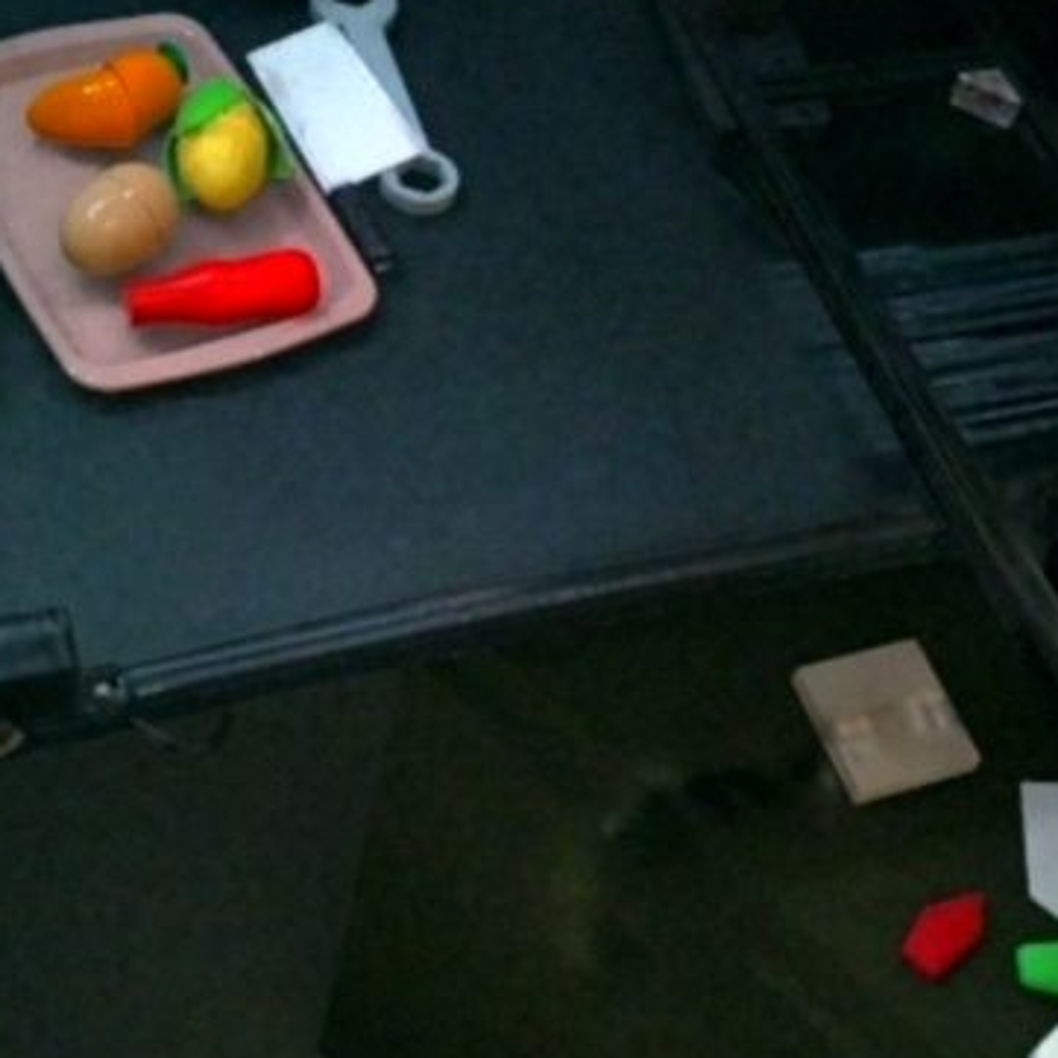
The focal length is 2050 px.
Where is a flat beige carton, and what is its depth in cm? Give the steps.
Pixel: (871, 719)
Opposite edges: (853, 653), (919, 785)
Span in the image = √((919 − 853)² + (785 − 653)²) = 148 px
Actual span ≈ 8.0 cm
Distance from the camera = focal length × actual span / span in the image = 2050 × 8.0 / 148 = 110.8 cm
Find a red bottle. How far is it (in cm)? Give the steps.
Pixel: (189, 300)
Opposite edges: (123, 307), (319, 279)
Span in the image = √((319 − 123)² + (307 − 279)²) = 198 px
Actual span ≈ 8.6 cm
Distance from the camera = focal length × actual span / span in the image = 2050 × 8.6 / 198 = 89.0 cm
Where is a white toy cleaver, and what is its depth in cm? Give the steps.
Pixel: (356, 139)
Opposite edges: (311, 169), (401, 117)
Span in the image = √((401 − 311)² + (169 − 117)²) = 104 px
Actual span ≈ 5.2 cm
Distance from the camera = focal length × actual span / span in the image = 2050 × 5.2 / 104 = 102.5 cm
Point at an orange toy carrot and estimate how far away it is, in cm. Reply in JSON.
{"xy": [165, 74], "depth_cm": 96.3}
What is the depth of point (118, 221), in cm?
89.5
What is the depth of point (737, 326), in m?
0.997
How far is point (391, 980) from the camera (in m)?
1.334
